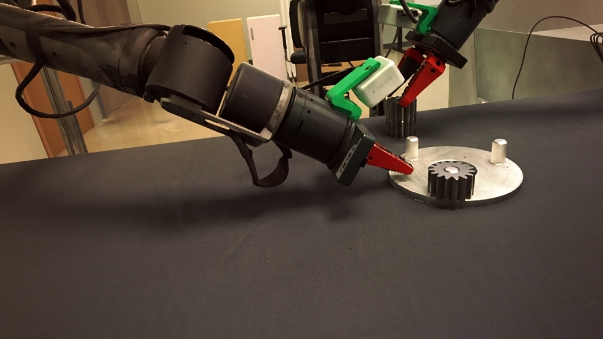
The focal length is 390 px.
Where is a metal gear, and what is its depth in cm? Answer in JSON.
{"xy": [400, 131], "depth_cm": 54.7}
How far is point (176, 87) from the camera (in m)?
0.313
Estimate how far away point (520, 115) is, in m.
0.587
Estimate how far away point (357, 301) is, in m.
0.275
